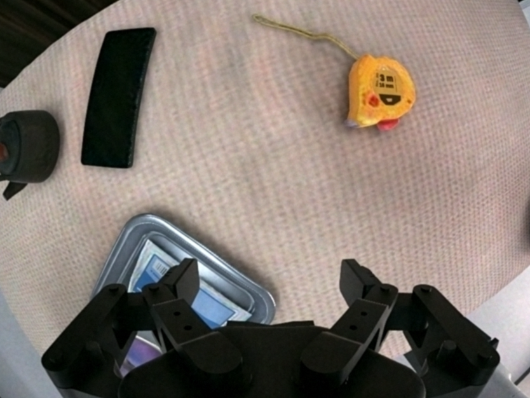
<question>what's the side-to-side gap from the fingers to the yellow tape measure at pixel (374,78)
Report lengths in meters. Count right as positive.</question>
<answer>0.102</answer>
<question>how far in front of the tool tip is the black teapot at pixel (40,128), along the approach
Report lengths in meters.</question>
<answer>0.060</answer>
<question>fingers to the black smartphone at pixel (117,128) how far
Report lengths in meters.</question>
<answer>0.213</answer>
<question>With a tolerance of 0.035 m, is the gripper pointed at the spot at (255,163)? Answer yes or no.</question>
<answer>No</answer>
<question>the depth at the yellow tape measure? Report lengths in meters.</question>
<answer>0.218</answer>
<question>Determine if the black teapot at pixel (40,128) is positioned left of the end effector. Answer yes or no.</question>
<answer>Yes</answer>
